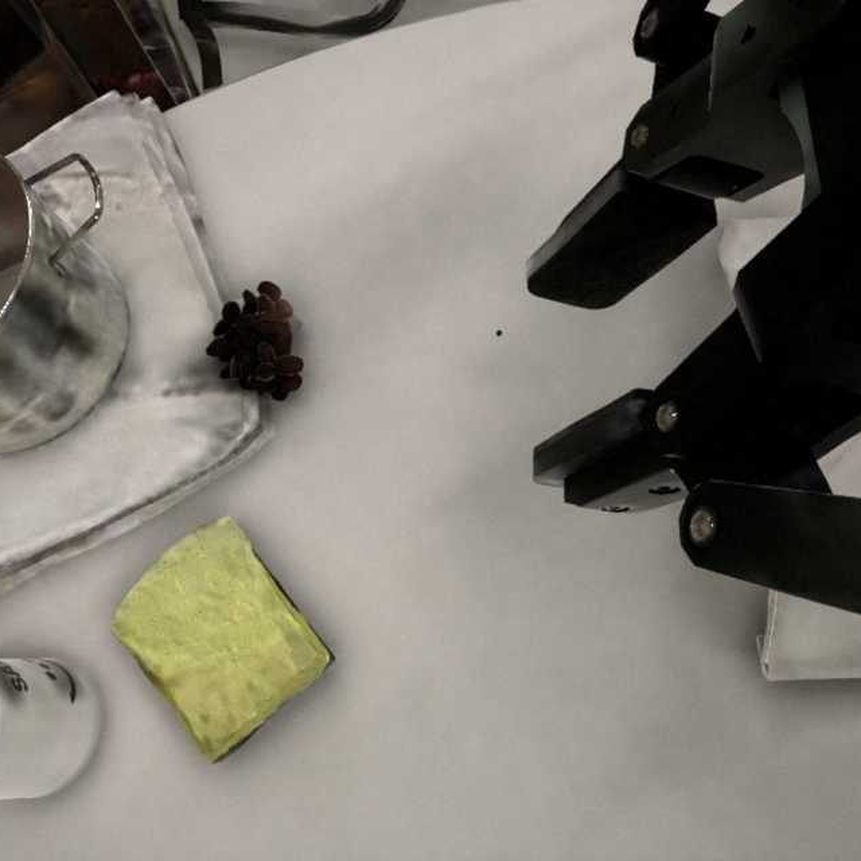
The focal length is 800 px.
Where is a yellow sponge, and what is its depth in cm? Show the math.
Pixel: (242, 631)
Endpoints: (160, 557), (275, 712)
Apparent span = sqrt((275 - 160)^2 + (712 - 557)^2) = 193 px
Real span: about 6.3 cm
Depth = focal length * real span / apparent span = 800 * 6.3 / 193 = 26.1 cm
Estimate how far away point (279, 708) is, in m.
0.253
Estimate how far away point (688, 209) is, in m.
0.146
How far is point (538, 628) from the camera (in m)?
0.256
